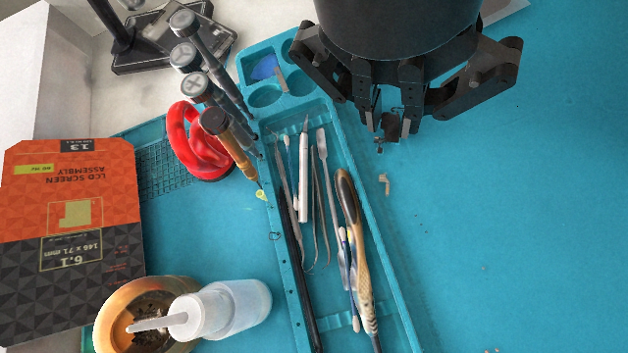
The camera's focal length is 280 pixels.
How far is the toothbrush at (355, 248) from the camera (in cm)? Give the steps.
Physical span ≈ 13.3 cm
Edge pixels: (343, 168), (370, 337)
Span in the image = √((370 − 343)² + (337 − 168)²) = 171 px
Distance = focal length × physical span / span in the image = 280 × 13.3 / 171 = 21.8 cm
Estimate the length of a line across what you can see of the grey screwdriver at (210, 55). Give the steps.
Physical span ≈ 8.3 cm
Edge pixels: (175, 11), (243, 96)
Span in the image = √((243 − 175)² + (96 − 11)²) = 109 px
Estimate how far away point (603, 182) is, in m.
0.208
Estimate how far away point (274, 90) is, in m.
0.310
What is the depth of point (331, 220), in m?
0.250
